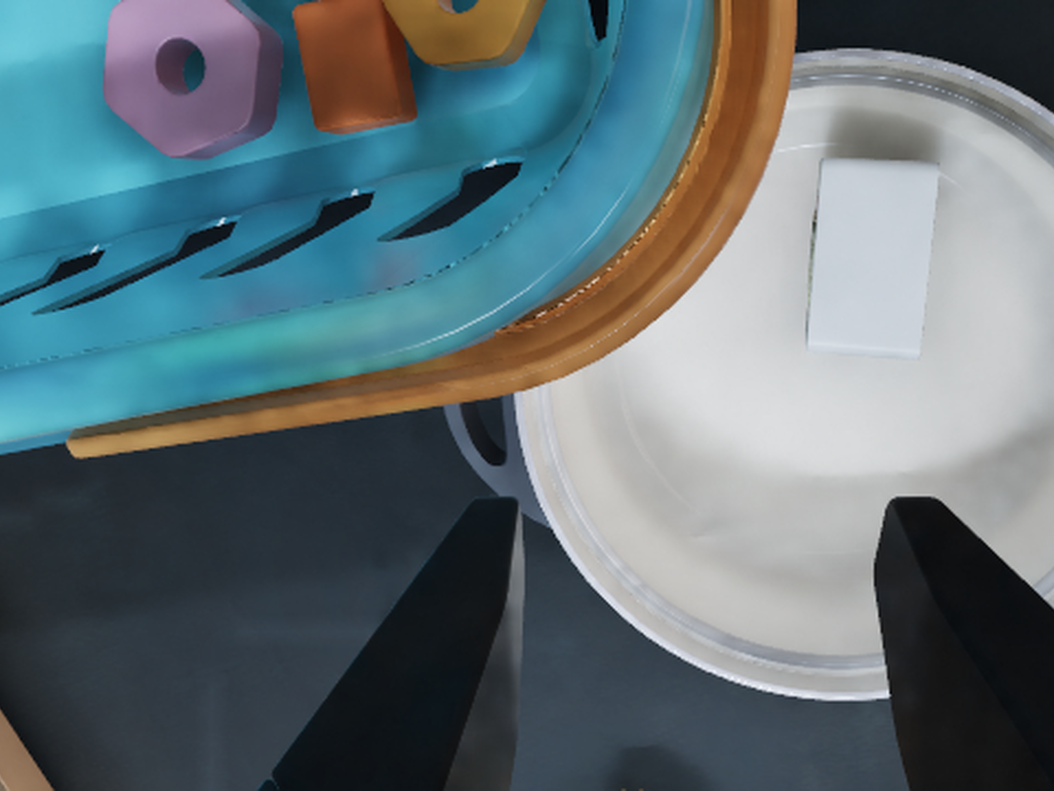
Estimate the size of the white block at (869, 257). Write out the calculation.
Actual size ~ 3.6 cm
Opposite edges: (860, 355), (879, 160)
Size in the image = sqrt((879 - 860)**2 + (355 - 160)**2) = 196 px
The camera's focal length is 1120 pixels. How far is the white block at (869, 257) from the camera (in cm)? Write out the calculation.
Distance = focal length * actual size / size in the image = 1120 * 3.6 / 196 = 20.6 cm
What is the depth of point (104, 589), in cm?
29.1
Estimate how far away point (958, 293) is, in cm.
24.3
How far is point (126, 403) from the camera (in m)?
0.14
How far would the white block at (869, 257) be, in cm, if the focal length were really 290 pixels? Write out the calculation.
Distance = focal length * actual size / size in the image = 290 * 3.6 / 196 = 5.3 cm
